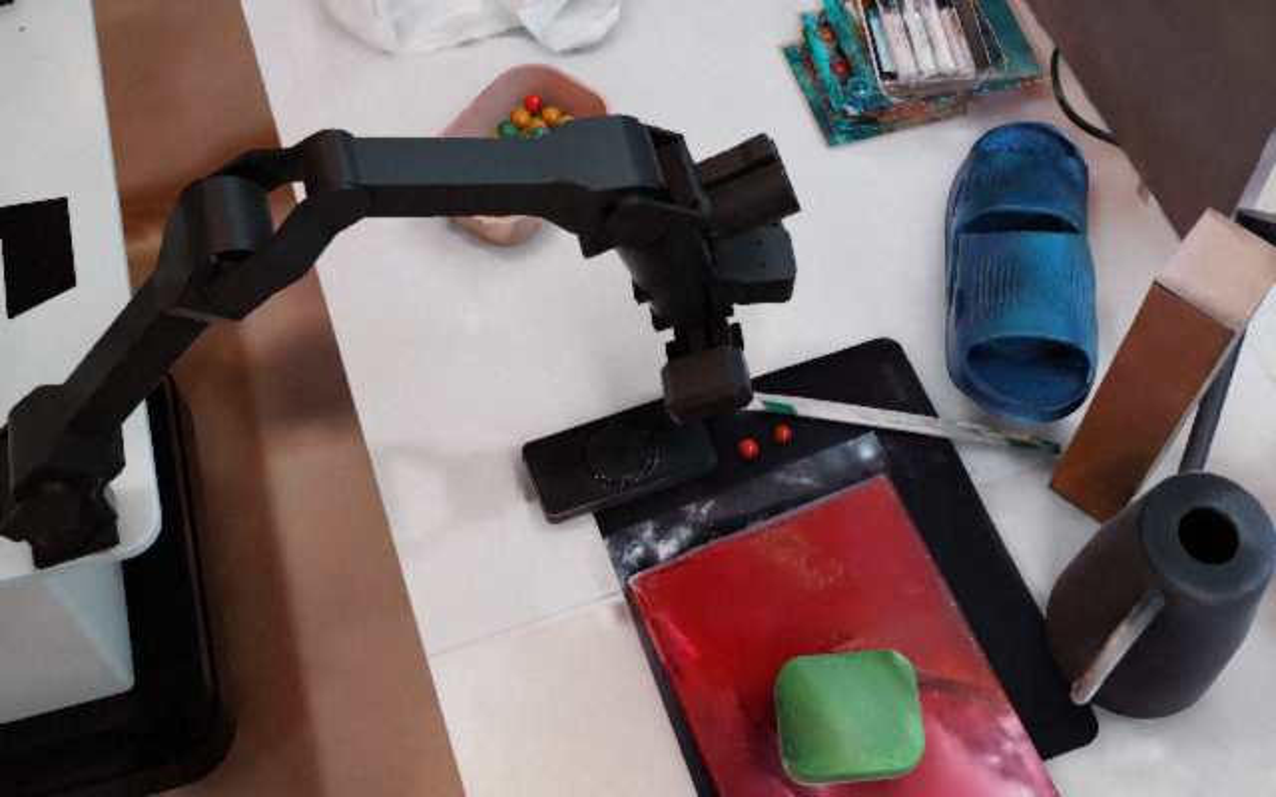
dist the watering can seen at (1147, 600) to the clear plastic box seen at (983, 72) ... 520 millimeters
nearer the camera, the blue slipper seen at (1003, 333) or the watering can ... The watering can
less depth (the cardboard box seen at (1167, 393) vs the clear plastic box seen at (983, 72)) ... The cardboard box
